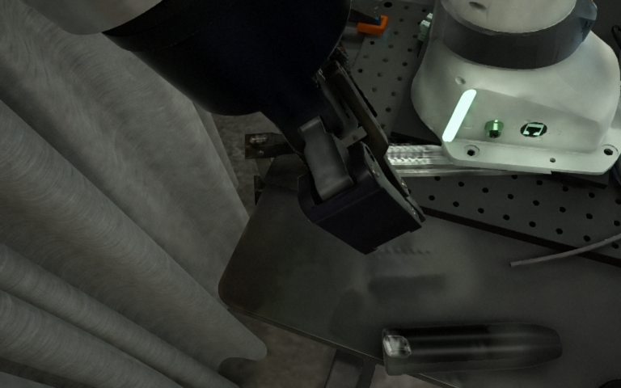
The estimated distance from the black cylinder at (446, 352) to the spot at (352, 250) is 14 centimeters.
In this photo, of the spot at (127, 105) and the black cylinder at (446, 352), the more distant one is the spot at (127, 105).
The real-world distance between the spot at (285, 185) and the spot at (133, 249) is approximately 22 centimeters.
